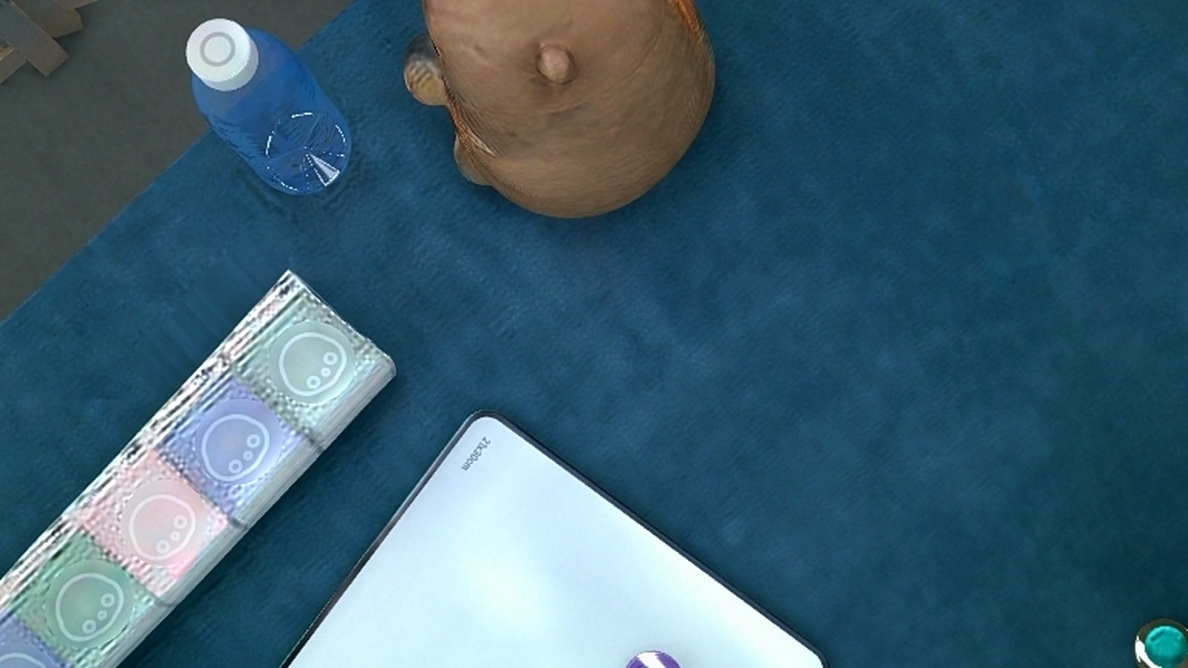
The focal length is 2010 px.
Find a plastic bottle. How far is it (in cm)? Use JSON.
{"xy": [307, 149], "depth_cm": 100.3}
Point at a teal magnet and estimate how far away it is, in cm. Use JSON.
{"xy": [1167, 654], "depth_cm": 98.7}
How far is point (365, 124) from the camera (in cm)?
108.4
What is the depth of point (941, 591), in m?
1.014
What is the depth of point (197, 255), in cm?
107.8
